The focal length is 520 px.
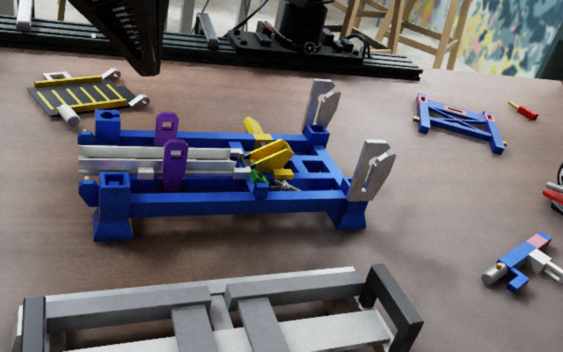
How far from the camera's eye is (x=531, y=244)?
479mm

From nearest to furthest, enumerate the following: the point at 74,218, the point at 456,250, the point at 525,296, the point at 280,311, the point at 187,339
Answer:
1. the point at 187,339
2. the point at 280,311
3. the point at 74,218
4. the point at 525,296
5. the point at 456,250

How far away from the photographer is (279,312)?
36.1 cm

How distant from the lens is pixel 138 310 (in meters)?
0.292

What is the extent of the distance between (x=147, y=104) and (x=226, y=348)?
1.140 ft

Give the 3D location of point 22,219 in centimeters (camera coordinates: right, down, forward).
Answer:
(-19.1, 3.2, 38.5)

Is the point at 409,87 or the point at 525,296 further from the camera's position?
the point at 409,87

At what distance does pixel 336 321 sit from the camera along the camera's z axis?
1.066ft

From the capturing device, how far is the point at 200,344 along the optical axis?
28.3 cm

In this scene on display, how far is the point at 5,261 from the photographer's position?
34.8cm

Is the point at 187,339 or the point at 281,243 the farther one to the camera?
the point at 281,243

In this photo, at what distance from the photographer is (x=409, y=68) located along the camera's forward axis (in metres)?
0.818

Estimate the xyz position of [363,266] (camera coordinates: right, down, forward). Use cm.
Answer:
(6.7, 7.3, 42.2)

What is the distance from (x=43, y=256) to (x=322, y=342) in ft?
0.655

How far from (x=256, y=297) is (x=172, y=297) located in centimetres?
5.1

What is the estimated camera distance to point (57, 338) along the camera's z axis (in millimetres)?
294

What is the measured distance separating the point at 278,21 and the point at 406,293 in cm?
186.6
